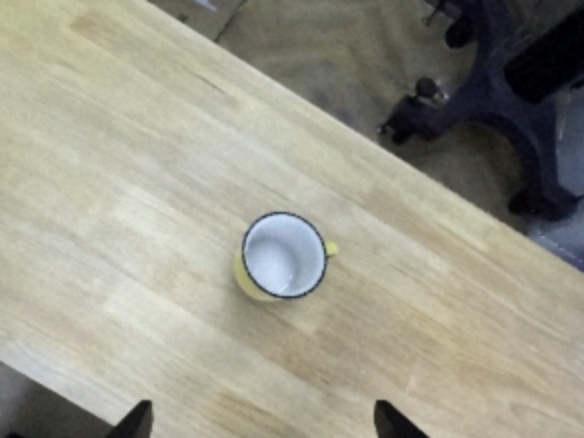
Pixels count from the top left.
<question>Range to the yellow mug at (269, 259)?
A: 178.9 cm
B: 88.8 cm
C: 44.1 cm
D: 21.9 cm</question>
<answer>C</answer>
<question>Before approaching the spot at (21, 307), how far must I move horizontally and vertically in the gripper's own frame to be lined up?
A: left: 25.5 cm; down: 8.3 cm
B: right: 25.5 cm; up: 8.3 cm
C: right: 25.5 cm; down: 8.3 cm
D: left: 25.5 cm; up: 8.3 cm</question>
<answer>A</answer>
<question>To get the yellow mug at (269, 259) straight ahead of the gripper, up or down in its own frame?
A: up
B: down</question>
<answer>B</answer>
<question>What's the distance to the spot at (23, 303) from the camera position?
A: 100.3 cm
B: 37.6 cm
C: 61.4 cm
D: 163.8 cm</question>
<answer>B</answer>
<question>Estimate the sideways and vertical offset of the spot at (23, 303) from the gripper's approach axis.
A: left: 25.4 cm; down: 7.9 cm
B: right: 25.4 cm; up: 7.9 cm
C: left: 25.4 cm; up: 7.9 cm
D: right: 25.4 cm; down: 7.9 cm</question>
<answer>A</answer>
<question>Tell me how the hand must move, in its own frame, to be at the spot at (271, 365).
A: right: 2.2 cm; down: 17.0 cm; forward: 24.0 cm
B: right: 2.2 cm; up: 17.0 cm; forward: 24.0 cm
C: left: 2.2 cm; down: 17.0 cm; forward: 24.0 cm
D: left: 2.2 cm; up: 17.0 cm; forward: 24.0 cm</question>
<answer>A</answer>
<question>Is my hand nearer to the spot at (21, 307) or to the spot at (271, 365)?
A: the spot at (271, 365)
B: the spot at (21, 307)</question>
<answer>A</answer>
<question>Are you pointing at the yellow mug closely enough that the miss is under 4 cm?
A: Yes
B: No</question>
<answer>B</answer>
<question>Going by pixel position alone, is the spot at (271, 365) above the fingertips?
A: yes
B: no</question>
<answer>A</answer>
